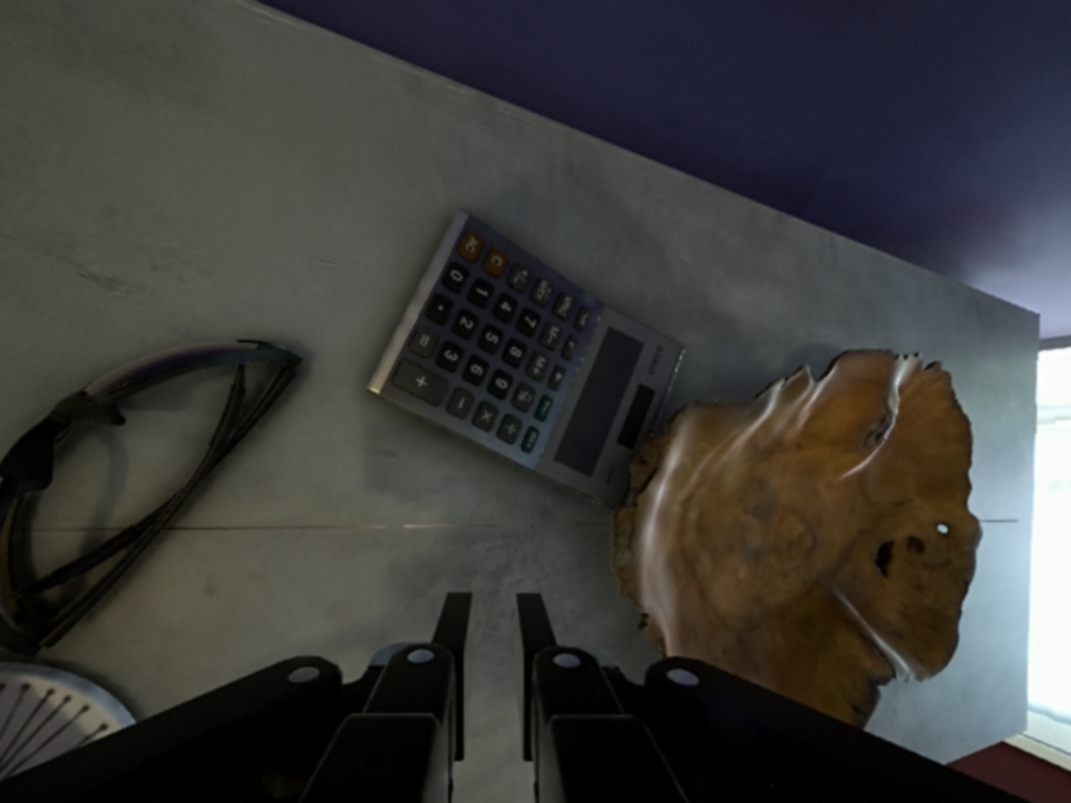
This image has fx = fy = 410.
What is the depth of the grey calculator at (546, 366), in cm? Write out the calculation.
Actual size ≈ 13.9 cm
Opposite edges: (412, 299), (658, 422)
Size in pixels = √((658 - 412)² + (422 - 299)²) = 275 px
Distance = focal length × actual size / size in pixels = 410 × 13.9 / 275 = 20.7 cm
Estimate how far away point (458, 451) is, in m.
0.21
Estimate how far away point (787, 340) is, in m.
0.30
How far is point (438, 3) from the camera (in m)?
0.19
